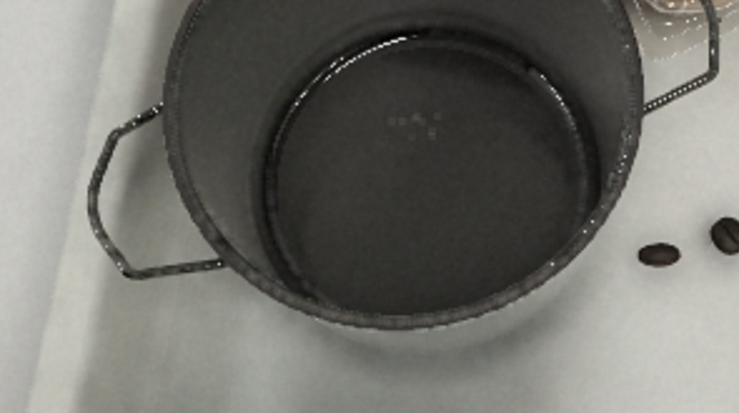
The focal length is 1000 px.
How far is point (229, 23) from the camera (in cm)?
21.6
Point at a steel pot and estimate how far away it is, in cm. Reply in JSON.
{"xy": [382, 186], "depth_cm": 26.0}
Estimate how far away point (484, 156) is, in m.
0.261
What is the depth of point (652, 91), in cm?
26.5
